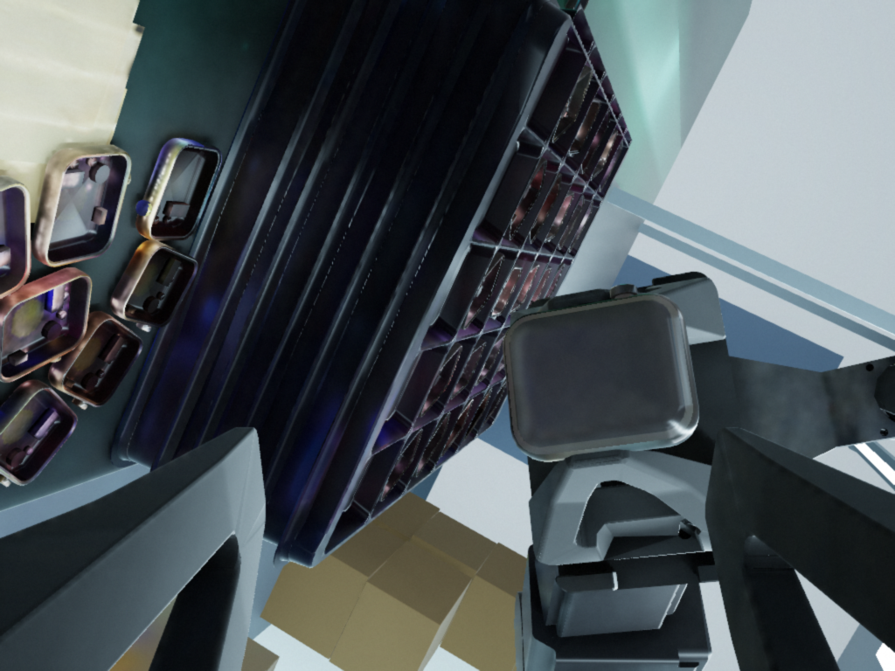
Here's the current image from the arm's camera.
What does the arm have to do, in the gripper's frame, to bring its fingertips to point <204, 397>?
left: 128mm, down: 166mm, forward: 287mm
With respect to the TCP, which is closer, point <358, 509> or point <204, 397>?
point <204, 397>
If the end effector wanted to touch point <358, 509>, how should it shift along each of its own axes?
left: 56mm, down: 257mm, forward: 314mm
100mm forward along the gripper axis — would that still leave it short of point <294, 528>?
yes
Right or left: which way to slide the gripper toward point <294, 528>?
left
